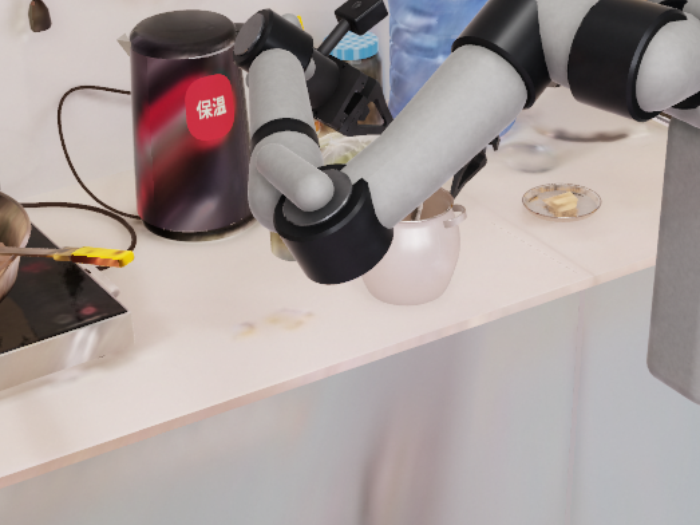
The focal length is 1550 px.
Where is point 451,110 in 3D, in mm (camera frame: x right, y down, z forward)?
(84, -127, 1316)

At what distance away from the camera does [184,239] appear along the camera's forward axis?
1957 mm

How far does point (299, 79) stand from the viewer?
1.47m

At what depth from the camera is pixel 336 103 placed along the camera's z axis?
1.66 metres

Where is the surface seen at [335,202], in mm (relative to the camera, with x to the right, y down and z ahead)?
(-13, -49, 1289)

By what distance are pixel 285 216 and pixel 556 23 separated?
11.01 inches

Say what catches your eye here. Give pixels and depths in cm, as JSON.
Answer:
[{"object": "spatula", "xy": [106, 257], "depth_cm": 155.0}, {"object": "small dish", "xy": [532, 201], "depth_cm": 203.2}]

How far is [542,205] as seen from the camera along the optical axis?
2.02 meters

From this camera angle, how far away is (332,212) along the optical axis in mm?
1282

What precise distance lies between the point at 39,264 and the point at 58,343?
17.1cm

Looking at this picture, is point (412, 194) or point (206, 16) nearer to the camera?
point (412, 194)

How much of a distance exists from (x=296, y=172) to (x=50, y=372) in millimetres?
500

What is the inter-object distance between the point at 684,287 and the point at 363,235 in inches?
13.68

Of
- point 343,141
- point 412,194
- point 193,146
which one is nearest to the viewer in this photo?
point 412,194

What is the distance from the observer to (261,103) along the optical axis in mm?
1436

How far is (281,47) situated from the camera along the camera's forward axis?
1510mm

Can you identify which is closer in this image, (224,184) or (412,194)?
(412,194)

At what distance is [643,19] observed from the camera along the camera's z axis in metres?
1.29
